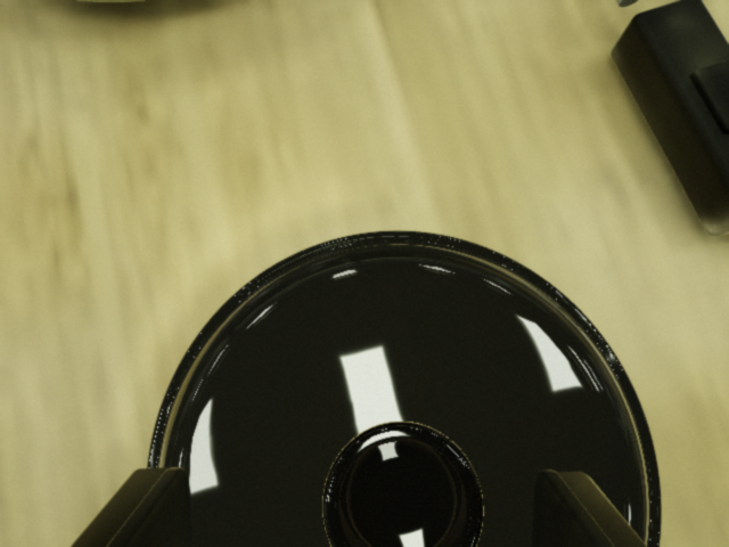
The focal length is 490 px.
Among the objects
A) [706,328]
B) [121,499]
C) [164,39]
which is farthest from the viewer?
[164,39]

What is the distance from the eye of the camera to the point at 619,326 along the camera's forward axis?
0.407ft

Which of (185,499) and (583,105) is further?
(583,105)

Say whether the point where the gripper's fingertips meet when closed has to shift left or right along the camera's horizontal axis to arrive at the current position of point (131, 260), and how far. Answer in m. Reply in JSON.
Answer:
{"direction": "left", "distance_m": 0.062}

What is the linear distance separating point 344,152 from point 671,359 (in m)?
0.099

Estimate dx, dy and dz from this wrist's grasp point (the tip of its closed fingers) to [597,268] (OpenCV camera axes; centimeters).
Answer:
(6.0, -3.8, 5.4)

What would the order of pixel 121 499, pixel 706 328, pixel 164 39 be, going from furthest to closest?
pixel 164 39
pixel 706 328
pixel 121 499

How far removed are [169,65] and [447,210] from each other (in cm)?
9.1

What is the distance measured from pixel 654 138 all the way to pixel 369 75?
0.080 m

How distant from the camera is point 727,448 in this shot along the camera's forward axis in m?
0.118

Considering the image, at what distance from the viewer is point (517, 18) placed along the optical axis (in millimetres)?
142

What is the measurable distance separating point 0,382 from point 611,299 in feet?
0.517

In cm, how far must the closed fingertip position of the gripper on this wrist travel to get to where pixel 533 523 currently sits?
2.5

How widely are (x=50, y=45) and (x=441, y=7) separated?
0.116 m

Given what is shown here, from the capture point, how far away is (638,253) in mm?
128

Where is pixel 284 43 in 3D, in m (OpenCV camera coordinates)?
(-0.023, -0.067, 0.143)

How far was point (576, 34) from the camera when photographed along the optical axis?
5.53 inches

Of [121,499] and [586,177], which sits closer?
[121,499]

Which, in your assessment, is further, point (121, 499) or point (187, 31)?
point (187, 31)

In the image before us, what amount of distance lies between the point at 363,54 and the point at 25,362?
12.3 cm

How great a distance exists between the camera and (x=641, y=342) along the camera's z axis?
0.404 ft

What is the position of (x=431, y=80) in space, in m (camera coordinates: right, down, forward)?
(0.019, -0.054, 0.139)

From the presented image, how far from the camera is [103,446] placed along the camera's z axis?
0.123m

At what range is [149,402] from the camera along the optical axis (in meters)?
0.124

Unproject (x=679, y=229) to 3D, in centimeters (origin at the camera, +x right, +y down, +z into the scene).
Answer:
(8.2, -1.1, 12.8)

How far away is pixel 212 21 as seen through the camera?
0.478 ft
